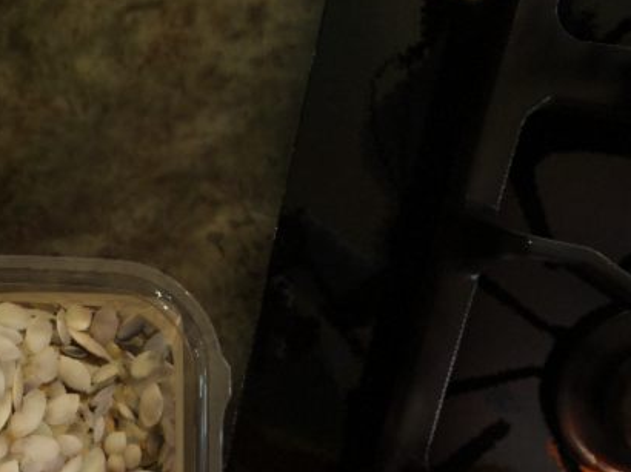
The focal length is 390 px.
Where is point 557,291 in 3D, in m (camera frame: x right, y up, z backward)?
(0.097, -0.028, -0.204)

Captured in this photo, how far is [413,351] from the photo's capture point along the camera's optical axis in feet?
0.553

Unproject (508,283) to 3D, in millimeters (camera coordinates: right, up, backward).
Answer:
(77, -24, -201)

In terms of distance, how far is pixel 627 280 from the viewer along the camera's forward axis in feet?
0.468

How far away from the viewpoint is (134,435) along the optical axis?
0.482ft

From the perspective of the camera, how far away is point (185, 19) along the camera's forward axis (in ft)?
0.571

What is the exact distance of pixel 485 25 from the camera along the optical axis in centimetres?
19.5

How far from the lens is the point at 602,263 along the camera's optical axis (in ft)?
0.464

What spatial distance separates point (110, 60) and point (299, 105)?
0.090 metres

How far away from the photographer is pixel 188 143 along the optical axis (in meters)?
0.176

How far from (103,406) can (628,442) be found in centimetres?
21.5

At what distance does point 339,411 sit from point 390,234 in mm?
87

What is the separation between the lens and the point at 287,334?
18.3 cm

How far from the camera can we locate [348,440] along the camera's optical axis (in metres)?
0.190

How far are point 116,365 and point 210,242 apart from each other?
2.83 inches

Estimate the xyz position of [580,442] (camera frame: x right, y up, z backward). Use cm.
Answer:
(10.9, -9.5, -20.2)
